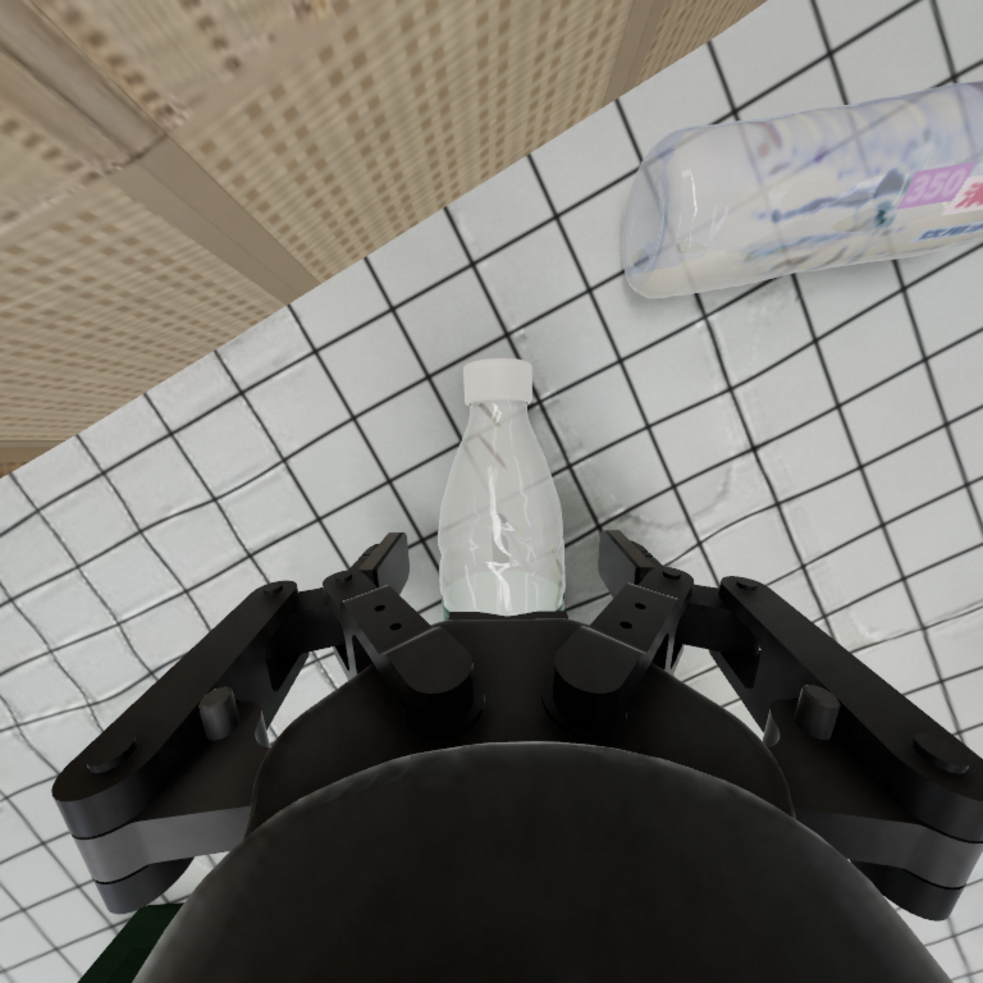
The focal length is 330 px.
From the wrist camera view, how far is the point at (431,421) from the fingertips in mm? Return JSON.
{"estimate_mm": 82}
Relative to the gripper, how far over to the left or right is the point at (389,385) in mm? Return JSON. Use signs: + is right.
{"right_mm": -62}
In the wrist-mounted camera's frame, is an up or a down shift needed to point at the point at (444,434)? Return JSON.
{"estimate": "up"}
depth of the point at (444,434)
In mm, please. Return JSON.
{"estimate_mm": 187}
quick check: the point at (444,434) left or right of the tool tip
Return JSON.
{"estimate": "left"}
